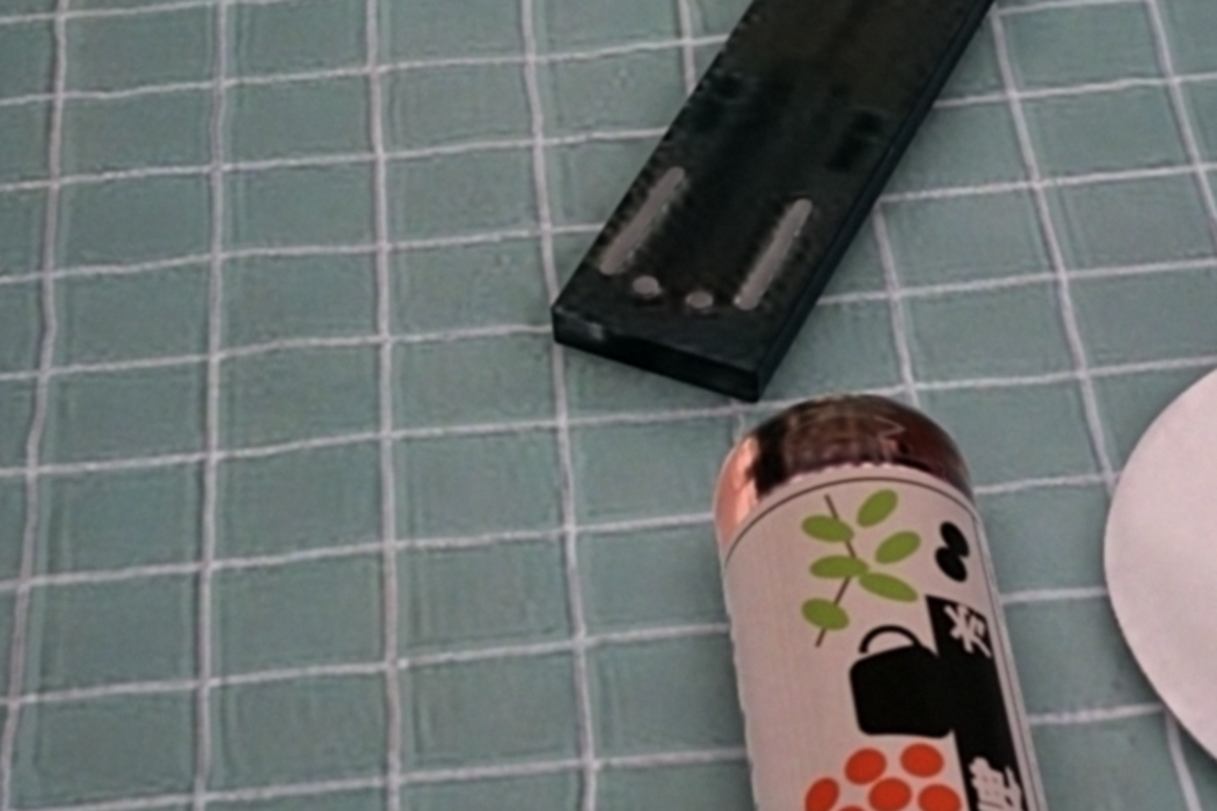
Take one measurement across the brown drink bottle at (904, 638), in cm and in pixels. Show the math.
Physical span ≈ 6.2 cm
Opposite edges: (735, 663), (1004, 624)
Apparent span = √((1004 - 735)² + (663 - 624)²) = 272 px
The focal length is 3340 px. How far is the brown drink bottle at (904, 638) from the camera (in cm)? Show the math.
Distance from the camera = focal length × physical span / apparent span = 3340 × 6.2 / 272 = 76.1 cm
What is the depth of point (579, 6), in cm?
100.6
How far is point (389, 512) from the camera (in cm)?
85.2
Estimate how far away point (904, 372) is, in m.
0.887
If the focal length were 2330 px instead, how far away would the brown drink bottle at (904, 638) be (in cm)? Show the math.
Distance from the camera = focal length × physical span / apparent span = 2330 × 6.2 / 272 = 53.1 cm
